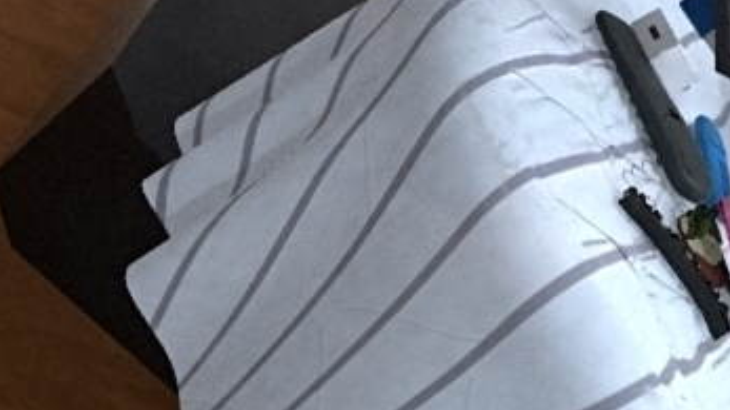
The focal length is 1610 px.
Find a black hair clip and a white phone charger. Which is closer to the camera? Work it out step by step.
Black hair clip: pixel (638, 213), depth ~ 95.2 cm
White phone charger: pixel (672, 66), depth ~ 111.0 cm
Depths: 95.2 < 111.0
Closer to the camera: black hair clip
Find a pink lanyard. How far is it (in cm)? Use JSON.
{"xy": [707, 249], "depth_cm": 100.2}
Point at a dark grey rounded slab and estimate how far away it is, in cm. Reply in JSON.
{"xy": [653, 93], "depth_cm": 106.6}
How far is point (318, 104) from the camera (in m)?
1.043
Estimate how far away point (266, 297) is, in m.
0.988
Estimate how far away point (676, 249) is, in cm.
95.0
